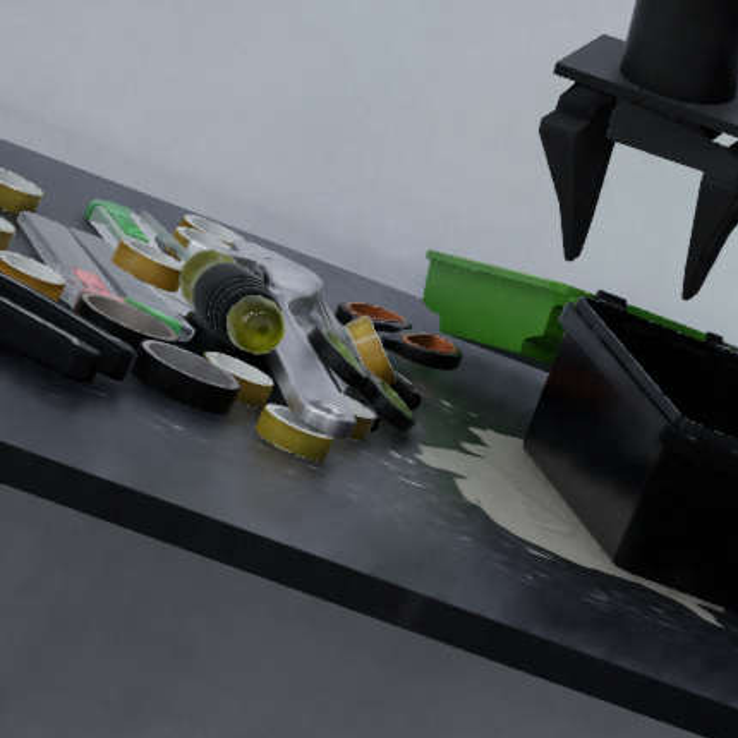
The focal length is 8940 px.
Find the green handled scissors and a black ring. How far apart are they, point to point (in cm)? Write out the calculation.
Green handled scissors: pixel (345, 362), depth ≈ 421.9 cm
Black ring: pixel (186, 381), depth ≈ 410.1 cm
Gap across the image ≈ 6.4 cm
Depth gap = 421.9 − 410.1 = 11.8 cm
Straight-line distance = √(gap across the image² + depth gap²) = √(6.4² + 11.8²) = 13.4 cm
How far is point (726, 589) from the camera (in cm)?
420.9
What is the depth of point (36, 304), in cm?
408.0
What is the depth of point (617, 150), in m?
4.58
